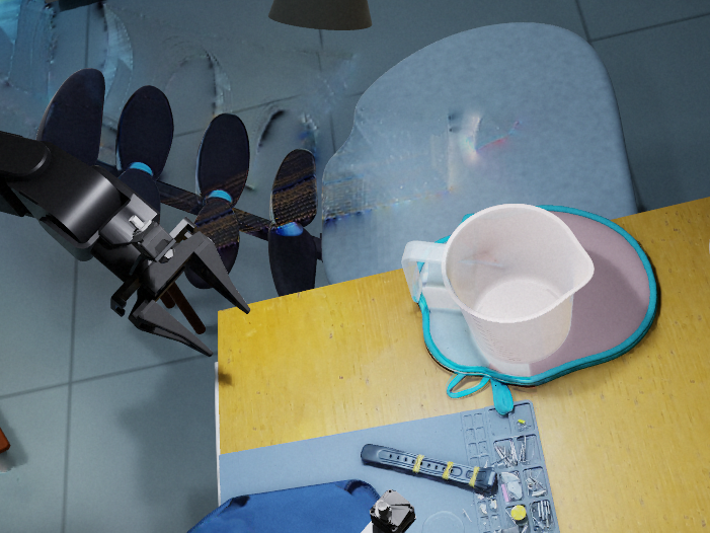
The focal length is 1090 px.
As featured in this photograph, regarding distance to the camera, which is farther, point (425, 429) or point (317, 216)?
point (317, 216)

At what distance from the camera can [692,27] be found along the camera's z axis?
7.828 ft

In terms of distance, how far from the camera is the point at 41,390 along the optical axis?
88.48 inches

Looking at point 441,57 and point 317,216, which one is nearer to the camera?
point 441,57

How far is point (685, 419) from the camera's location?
40.27 inches

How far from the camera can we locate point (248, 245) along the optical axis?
2.330 meters

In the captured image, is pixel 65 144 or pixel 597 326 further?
pixel 65 144

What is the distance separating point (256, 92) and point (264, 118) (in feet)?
0.279

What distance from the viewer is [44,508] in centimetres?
210.1

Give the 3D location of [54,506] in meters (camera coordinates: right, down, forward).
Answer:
(-0.574, 0.457, 2.098)

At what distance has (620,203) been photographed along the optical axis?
1646 millimetres

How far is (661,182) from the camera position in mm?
2190

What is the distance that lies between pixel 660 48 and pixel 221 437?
5.333ft

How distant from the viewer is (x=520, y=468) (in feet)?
3.371

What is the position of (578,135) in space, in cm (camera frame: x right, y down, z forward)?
(35.5, -20.8, 173.0)

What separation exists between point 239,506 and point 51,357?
1.334 meters

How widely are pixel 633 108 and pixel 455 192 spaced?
75.4cm

